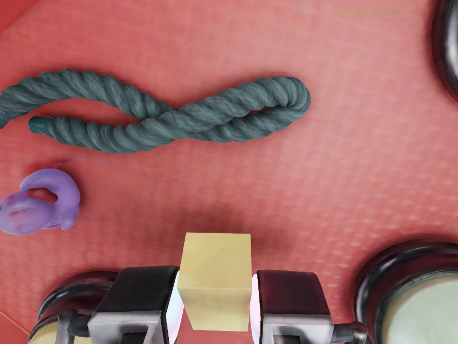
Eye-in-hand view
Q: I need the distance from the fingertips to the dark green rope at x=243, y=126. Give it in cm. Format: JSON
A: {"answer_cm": 7.7}
